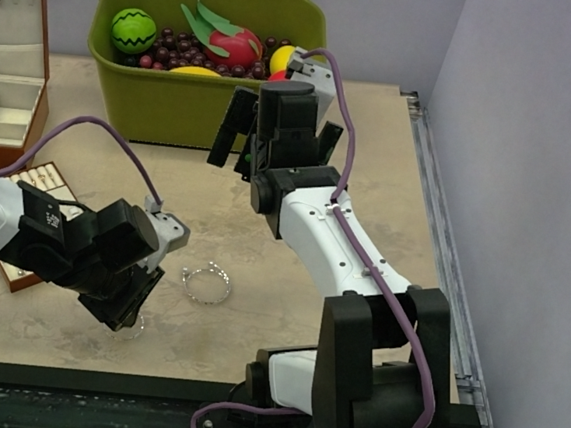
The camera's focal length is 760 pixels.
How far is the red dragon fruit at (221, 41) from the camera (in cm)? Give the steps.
True size ~ 13.1 cm
Edges: (188, 21), (254, 61)
Size in pixels = sqrt((254 - 188)**2 + (61 - 21)**2) = 77 px
Distance from the camera = focal length * true size / size in pixels = 760 * 13.1 / 77 = 129.3 cm
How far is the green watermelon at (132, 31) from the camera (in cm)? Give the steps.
True size ~ 7.8 cm
Edges: (110, 31), (156, 31)
Size in pixels = 156 - 110 = 46 px
Distance from the camera = focal length * true size / size in pixels = 760 * 7.8 / 46 = 128.9 cm
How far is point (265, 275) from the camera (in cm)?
112.4
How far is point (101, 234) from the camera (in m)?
0.80
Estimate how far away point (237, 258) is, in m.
1.14
